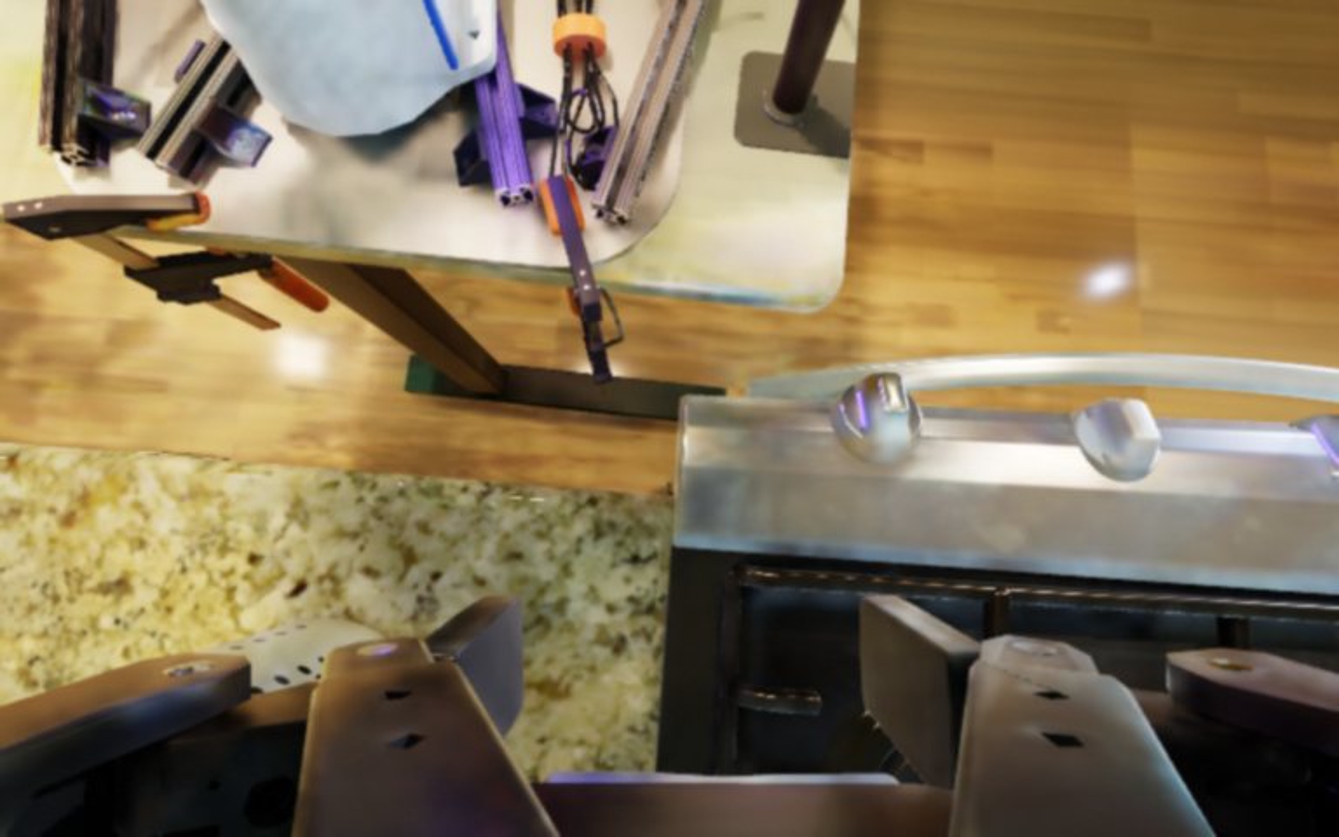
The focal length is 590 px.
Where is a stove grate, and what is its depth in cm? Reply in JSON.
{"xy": [1233, 633], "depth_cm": 31.4}
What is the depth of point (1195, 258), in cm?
133.7
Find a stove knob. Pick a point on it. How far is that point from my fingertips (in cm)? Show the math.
Where the fingertips would meet: at (690, 640), depth ≈ 12.2 cm
Stove knob: at (870, 414), depth ≈ 31.7 cm
Ahead = object depth − fingertip depth = 31.7 − 12.2 = 19.5 cm
Right of the fingertips ≈ 10.3 cm
Down from the fingertips ≈ -4.8 cm
Distance = √(ahead² + right² + down²) = √(19.5² + 10.3² + (-4.8)²) = 22.6 cm
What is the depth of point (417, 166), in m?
0.411
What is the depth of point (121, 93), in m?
0.398
